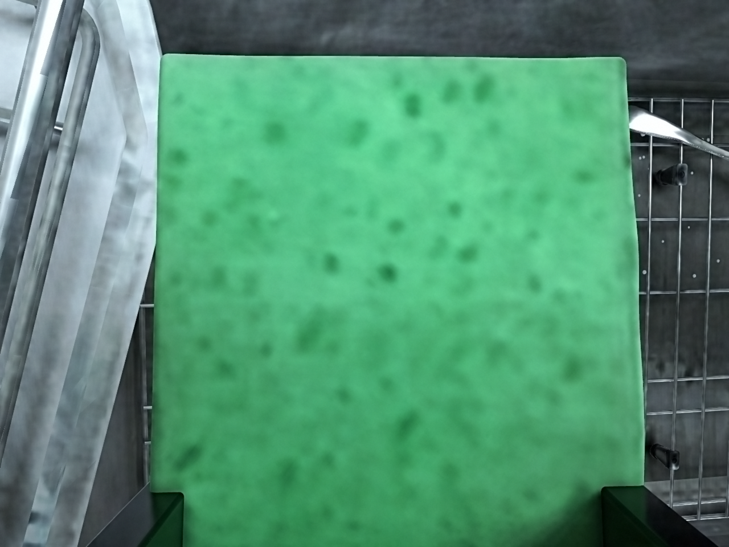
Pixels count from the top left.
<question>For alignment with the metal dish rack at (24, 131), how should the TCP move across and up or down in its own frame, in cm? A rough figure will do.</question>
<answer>You'd move 8 cm to the left and 7 cm up.</answer>
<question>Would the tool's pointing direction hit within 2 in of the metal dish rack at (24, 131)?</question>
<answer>nope</answer>
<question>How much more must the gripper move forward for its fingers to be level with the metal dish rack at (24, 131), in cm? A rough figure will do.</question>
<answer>3 cm more.</answer>
